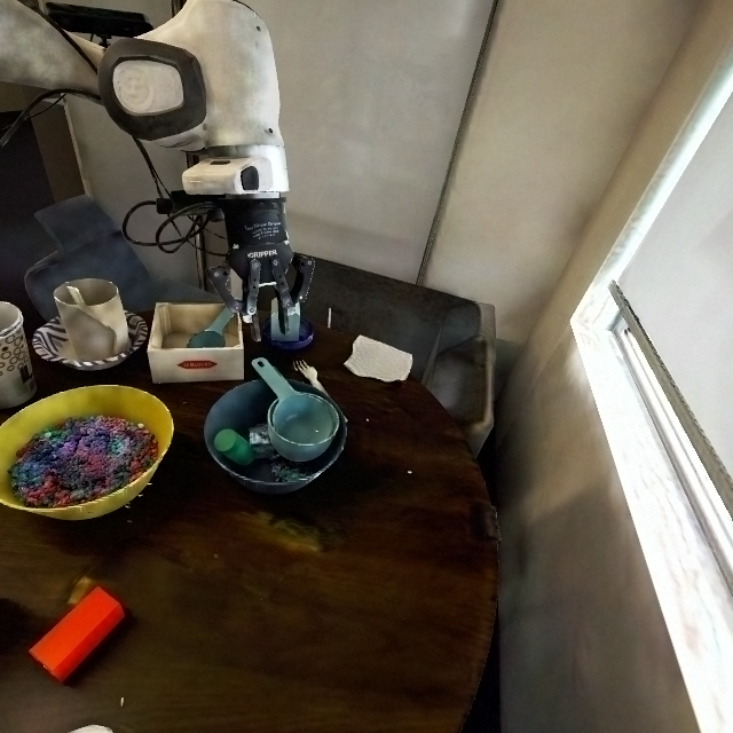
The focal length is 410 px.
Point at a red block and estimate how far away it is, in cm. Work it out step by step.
Pixel: (80, 637)
Opposite edges: (64, 618), (94, 648)
Size in pixels = sqrt((94 - 64)^2 + (648 - 618)^2) = 42 px
Real size ≈ 3.8 cm
Distance = focal length * real size / size in pixels = 410 * 3.8 / 42 = 37.1 cm
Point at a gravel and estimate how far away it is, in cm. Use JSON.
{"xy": [85, 443], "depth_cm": 48.7}
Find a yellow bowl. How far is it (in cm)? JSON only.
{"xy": [39, 417], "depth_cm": 47.3}
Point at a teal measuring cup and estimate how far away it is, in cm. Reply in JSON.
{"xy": [313, 450], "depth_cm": 49.8}
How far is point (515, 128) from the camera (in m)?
1.468
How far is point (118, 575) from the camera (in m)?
0.407
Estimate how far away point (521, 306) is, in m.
1.847
